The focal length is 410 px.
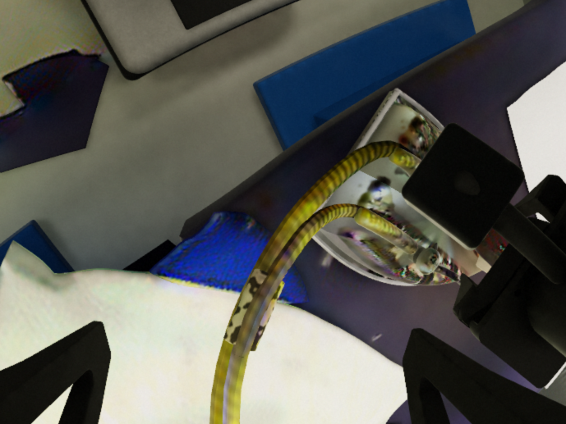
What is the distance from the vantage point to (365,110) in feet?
1.01

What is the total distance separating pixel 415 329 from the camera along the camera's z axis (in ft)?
0.36

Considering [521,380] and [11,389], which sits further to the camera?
[521,380]

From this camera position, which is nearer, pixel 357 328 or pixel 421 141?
pixel 421 141

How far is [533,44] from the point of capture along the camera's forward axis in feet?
1.16

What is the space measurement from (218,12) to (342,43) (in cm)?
41.8

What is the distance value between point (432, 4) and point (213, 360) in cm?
125.4

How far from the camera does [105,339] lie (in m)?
0.11

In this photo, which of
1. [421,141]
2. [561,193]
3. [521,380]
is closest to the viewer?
[561,193]

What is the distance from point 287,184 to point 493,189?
0.16 meters

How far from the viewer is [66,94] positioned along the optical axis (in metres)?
0.84

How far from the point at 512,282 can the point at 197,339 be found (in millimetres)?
207

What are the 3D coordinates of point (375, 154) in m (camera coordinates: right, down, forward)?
(0.050, -0.032, 0.221)

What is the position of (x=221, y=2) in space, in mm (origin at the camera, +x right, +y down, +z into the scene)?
(-116, -415, 734)

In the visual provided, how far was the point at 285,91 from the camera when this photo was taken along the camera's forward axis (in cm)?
102.2

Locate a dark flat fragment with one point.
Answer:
(14,135)

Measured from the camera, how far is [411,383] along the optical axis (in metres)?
0.11

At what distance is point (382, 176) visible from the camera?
0.924ft
